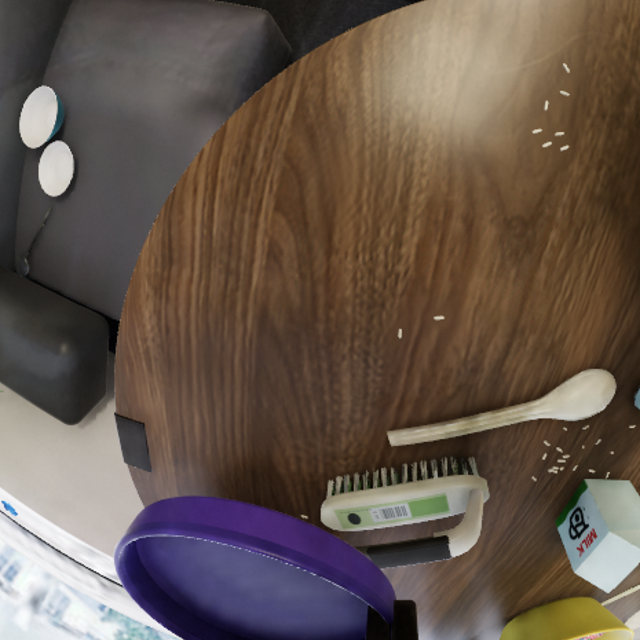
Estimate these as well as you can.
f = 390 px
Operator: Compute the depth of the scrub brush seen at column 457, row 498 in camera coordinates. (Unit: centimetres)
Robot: 20.7 cm.
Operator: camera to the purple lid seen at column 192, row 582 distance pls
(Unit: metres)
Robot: 0.112 m.
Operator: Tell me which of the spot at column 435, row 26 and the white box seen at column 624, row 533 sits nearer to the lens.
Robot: The spot at column 435, row 26.
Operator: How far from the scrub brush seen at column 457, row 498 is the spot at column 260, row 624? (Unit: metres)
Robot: 0.141 m.
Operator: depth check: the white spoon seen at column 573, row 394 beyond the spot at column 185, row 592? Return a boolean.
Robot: True
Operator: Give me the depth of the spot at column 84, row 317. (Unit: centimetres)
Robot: 96.4 cm.
